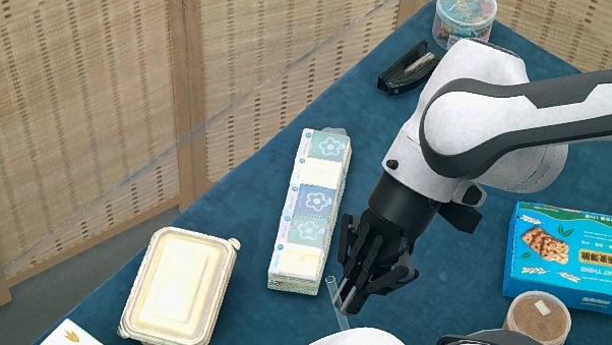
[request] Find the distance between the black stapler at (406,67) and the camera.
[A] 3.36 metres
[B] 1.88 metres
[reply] [B]
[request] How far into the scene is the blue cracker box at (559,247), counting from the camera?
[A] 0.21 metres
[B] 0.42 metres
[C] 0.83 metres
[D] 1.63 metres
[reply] [D]
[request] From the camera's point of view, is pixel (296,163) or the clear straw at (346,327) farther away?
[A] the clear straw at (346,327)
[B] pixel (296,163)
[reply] [B]
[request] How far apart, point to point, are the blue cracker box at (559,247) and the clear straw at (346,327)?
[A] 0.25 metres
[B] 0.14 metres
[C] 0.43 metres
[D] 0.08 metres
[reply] [C]
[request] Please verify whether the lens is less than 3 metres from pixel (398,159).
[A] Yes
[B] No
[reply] [A]
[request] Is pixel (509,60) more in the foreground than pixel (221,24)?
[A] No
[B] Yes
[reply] [B]
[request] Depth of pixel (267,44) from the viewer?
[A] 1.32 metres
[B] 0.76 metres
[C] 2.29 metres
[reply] [C]
